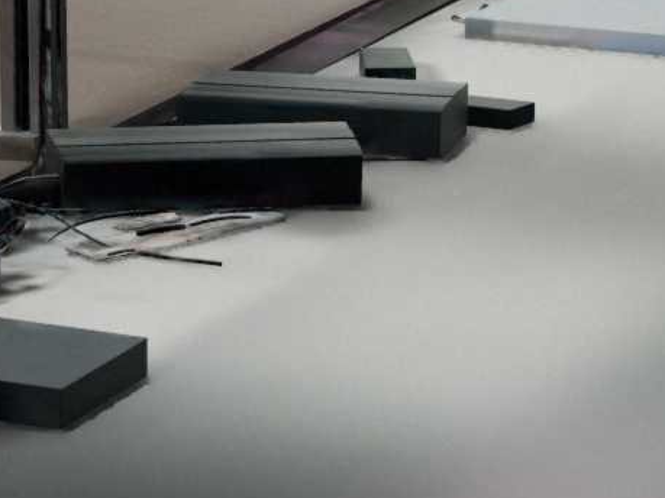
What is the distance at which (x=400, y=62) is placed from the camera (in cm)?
344.5

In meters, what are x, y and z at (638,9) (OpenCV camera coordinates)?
(0.323, -0.254, 3.787)

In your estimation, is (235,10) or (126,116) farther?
(235,10)

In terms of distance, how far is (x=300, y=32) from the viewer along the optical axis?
3.658 m

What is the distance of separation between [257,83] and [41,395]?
0.930 m

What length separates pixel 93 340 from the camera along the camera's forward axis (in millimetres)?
2425

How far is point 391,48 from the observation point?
3.518m

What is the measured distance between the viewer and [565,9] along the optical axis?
3777 millimetres

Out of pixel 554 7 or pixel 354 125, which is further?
pixel 554 7

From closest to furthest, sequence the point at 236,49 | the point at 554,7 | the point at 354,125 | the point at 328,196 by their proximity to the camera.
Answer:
the point at 328,196 → the point at 354,125 → the point at 236,49 → the point at 554,7

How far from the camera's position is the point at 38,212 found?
9.313ft

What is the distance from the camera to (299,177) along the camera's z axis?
2.931 metres

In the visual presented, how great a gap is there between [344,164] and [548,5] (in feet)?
2.986

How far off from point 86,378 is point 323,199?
629 mm

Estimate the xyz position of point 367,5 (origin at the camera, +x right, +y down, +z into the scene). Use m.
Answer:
(0.037, -0.263, 3.862)

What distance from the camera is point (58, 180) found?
9.546 ft

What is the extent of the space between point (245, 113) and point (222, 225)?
0.991ft

